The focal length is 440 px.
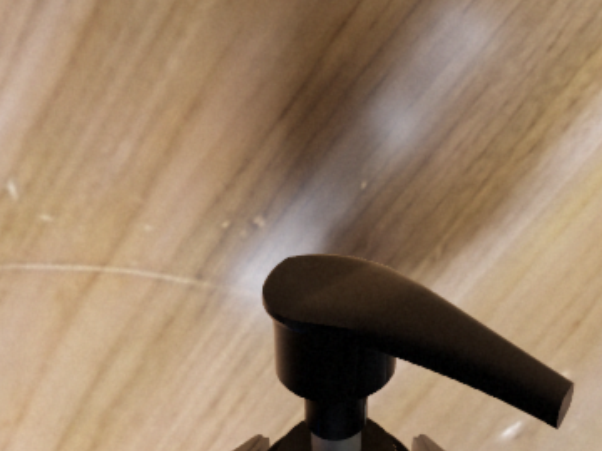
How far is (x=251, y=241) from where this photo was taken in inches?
5.50

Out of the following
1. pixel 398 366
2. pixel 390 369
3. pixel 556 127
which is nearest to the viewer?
pixel 390 369

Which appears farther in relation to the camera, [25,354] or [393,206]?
[25,354]

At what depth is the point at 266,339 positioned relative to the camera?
15.1cm

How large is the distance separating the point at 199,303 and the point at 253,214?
35mm

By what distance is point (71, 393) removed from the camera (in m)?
0.167

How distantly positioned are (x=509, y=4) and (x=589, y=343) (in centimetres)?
11.1

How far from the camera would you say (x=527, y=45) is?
11.0 centimetres

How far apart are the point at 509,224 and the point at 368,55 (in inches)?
2.60

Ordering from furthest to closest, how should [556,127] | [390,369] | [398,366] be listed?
[398,366] > [556,127] > [390,369]

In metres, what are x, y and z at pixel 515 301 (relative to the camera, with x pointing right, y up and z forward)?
(0.070, -0.024, 0.137)

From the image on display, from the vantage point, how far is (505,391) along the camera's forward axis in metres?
0.043

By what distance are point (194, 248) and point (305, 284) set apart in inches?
3.40

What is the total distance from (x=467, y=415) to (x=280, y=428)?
65 mm

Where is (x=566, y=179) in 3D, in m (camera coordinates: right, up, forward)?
(0.079, 0.014, 0.121)

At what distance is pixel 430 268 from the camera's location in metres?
0.136

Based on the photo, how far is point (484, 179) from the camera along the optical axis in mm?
124

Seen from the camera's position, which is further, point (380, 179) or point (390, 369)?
point (380, 179)

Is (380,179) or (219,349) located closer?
(380,179)

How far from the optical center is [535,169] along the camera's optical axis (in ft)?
0.399

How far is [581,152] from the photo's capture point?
0.388 feet

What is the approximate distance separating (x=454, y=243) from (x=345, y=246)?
1.33 inches

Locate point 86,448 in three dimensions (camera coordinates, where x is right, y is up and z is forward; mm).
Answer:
(-74, -77, 174)
